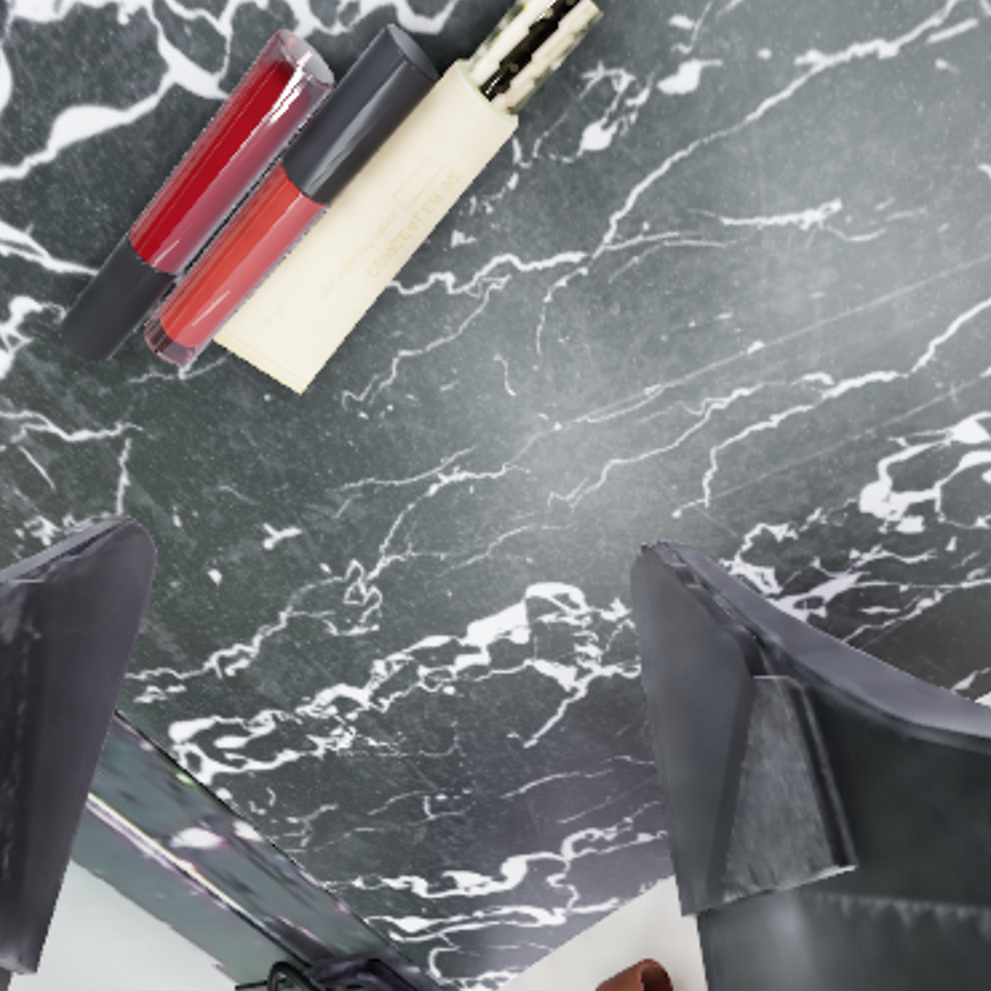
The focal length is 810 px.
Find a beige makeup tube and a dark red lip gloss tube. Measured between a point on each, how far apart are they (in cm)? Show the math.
Beige makeup tube: pixel (295, 319), depth ≈ 21.8 cm
Dark red lip gloss tube: pixel (260, 100), depth ≈ 18.1 cm
Difference in the image plane ≈ 3.9 cm
Depth difference = 21.8 − 18.1 = 3.7 cm
Distance = √(difference in the image plane² + depth difference²) = √(3.9² + 3.7²) = 5.4 cm
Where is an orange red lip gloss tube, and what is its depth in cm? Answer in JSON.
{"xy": [239, 273], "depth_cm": 20.7}
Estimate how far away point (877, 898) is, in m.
0.073
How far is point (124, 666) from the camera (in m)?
0.133
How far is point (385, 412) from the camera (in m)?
0.245
